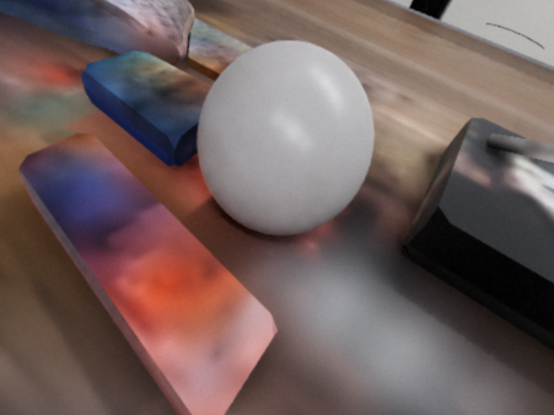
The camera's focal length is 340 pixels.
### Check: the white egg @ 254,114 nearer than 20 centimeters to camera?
yes

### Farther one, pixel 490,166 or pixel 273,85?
pixel 490,166

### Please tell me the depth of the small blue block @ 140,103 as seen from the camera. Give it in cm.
about 10.0 centimeters

